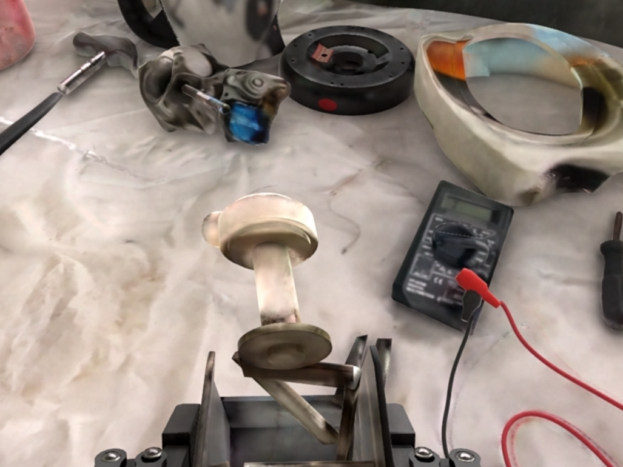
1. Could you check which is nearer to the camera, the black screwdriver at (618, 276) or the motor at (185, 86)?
I'd say the black screwdriver.
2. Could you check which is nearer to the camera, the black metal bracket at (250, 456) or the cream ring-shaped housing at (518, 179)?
I'd say the black metal bracket.
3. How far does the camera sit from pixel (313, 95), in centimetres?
Estimated at 61 centimetres.
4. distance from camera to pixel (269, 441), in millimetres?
The camera is 229 millimetres from pixel (269, 441).
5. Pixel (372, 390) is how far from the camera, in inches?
Approximately 6 inches.
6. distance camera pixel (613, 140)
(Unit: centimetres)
It's 53 centimetres away.
